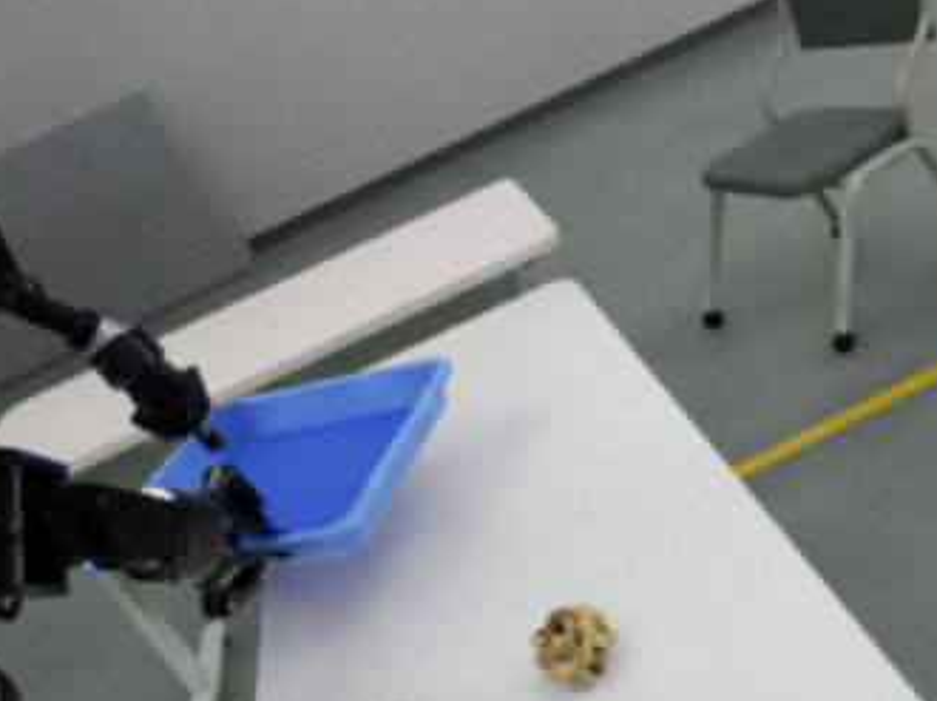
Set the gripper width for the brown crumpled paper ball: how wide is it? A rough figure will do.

7 centimetres

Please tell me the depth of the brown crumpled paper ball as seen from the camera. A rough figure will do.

73 centimetres

